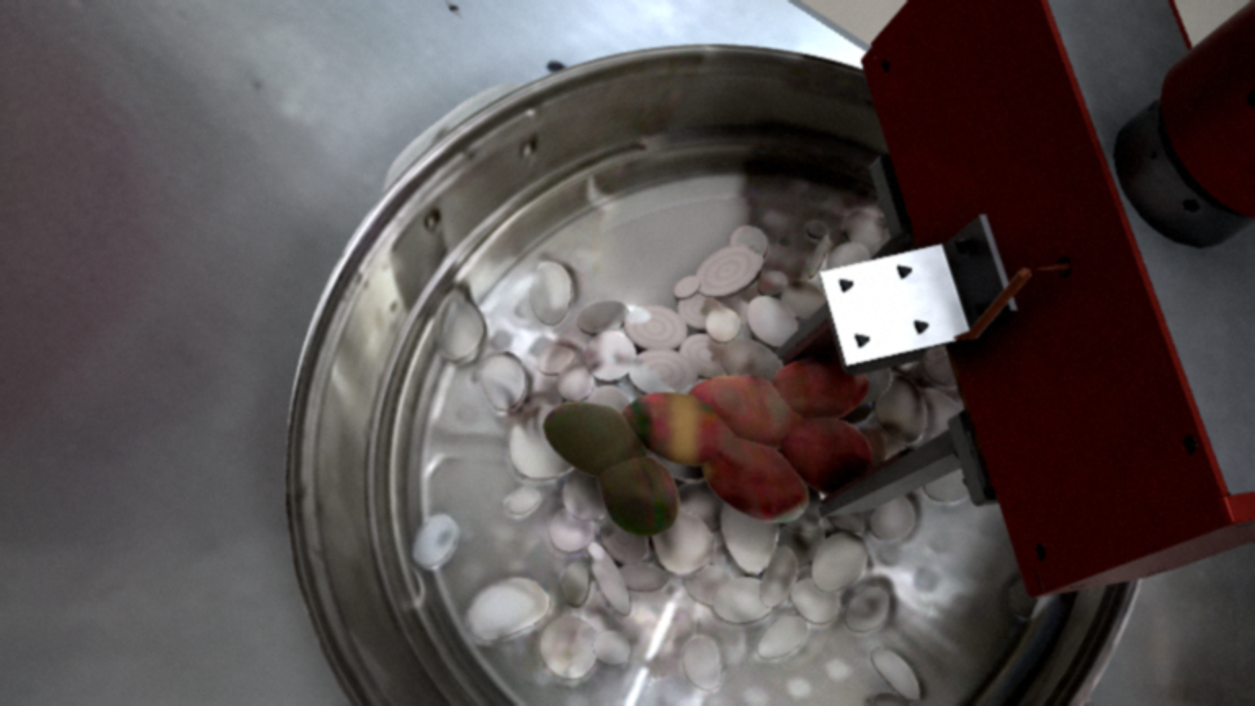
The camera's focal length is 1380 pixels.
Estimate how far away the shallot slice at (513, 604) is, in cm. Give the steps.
Real size ~ 3.0 cm
Opposite edges: (469, 627), (543, 589)
Size in the image = sqrt((543 - 469)**2 + (627 - 589)**2) = 83 px
Depth = focal length * real size / size in the image = 1380 * 3.0 / 83 = 49.9 cm
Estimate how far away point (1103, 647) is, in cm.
41.4
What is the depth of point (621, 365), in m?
0.52
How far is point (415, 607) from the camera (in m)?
0.49
